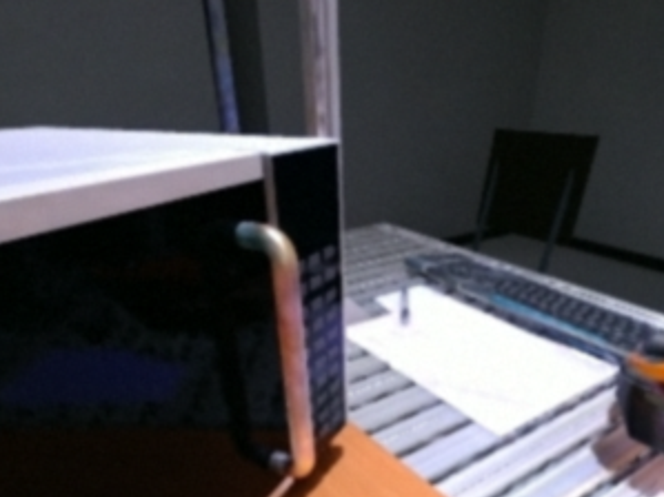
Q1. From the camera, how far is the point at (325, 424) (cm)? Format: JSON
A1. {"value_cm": 37.1}

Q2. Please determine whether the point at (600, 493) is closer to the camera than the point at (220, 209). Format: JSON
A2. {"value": false}

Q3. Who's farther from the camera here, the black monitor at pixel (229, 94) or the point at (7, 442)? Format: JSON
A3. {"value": "black monitor at pixel (229, 94)"}

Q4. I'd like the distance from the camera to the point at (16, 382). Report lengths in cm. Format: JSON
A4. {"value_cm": 17.1}

